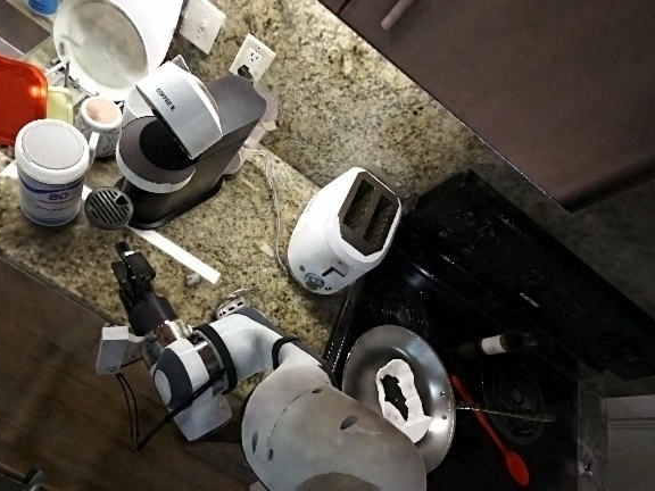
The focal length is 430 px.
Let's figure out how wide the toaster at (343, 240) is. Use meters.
0.312m
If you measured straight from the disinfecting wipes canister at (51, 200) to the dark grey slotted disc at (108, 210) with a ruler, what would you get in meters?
0.114m
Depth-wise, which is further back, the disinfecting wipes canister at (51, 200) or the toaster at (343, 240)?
The toaster
